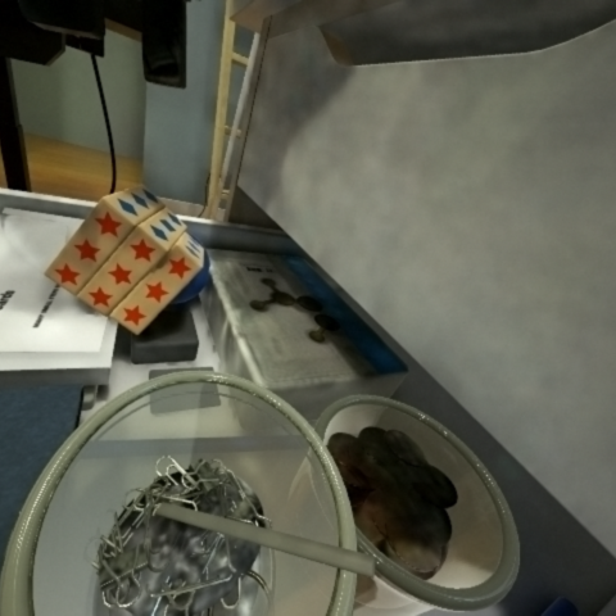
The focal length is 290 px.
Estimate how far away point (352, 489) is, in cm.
11.0
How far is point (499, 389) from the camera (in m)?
0.074
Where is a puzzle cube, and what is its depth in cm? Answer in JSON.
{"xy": [116, 266], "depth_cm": 14.9}
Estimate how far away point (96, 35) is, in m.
0.088
